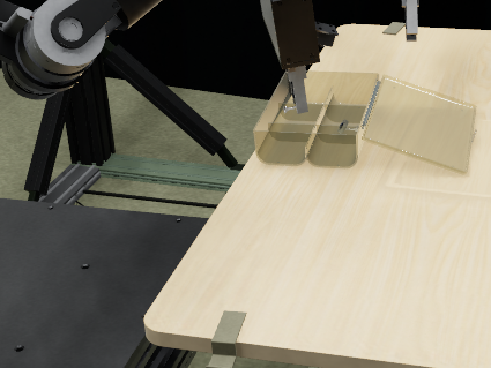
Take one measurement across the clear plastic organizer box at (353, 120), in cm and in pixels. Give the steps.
True size: about 25.7 cm
Edge pixels: (261, 116), (473, 126)
Size in pixels = sqrt((473 - 261)^2 + (126 - 116)^2) = 212 px
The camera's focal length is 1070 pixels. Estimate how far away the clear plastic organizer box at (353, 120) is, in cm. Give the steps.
Depth = focal length * true size / size in pixels = 1070 * 25.7 / 212 = 129.7 cm
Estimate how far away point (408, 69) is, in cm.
147.8
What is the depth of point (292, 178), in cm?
121.2
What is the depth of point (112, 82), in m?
3.057
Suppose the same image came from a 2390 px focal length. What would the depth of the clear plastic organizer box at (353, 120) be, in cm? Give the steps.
Depth = focal length * true size / size in pixels = 2390 * 25.7 / 212 = 289.7 cm
